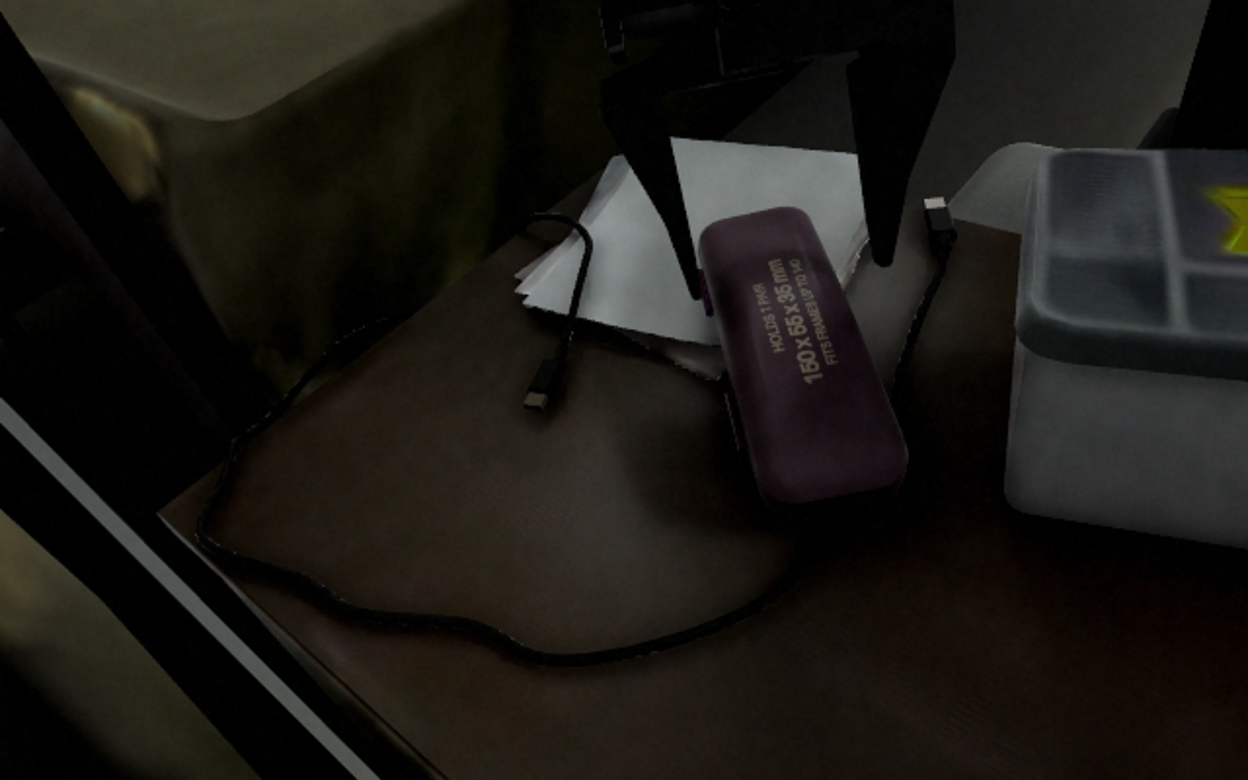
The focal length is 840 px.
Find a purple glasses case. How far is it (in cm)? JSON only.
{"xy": [835, 424], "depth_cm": 26.6}
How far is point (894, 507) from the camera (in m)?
0.28
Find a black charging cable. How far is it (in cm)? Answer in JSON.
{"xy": [270, 418], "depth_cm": 36.9}
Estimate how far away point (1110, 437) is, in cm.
23.4
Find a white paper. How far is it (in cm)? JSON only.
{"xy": [611, 178], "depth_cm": 46.0}
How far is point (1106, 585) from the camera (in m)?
0.25
